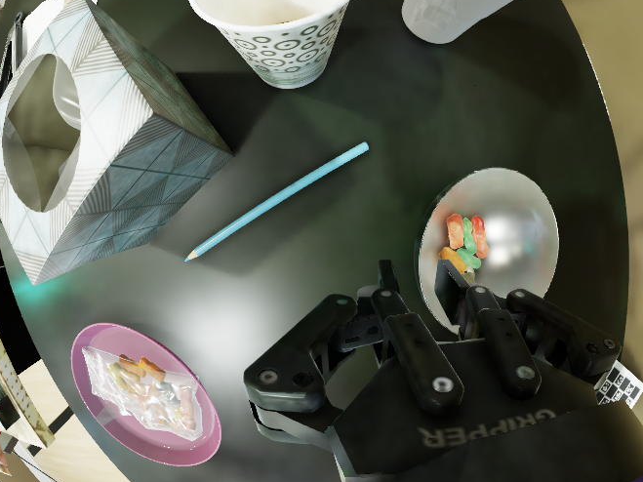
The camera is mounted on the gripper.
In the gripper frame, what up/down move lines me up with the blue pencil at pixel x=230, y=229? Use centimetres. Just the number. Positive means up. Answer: +1.1
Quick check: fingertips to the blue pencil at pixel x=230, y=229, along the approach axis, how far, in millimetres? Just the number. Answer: 53
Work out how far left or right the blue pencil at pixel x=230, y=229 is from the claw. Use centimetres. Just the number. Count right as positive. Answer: -12.8
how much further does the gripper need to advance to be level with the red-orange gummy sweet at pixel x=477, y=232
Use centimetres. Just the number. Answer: 7.1
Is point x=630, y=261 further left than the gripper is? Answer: No
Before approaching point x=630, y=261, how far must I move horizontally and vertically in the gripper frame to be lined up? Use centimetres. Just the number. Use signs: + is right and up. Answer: +36.1, -4.7
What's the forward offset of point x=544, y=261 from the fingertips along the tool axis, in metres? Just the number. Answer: 0.034
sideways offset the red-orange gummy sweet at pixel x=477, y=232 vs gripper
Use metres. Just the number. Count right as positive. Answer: +0.072
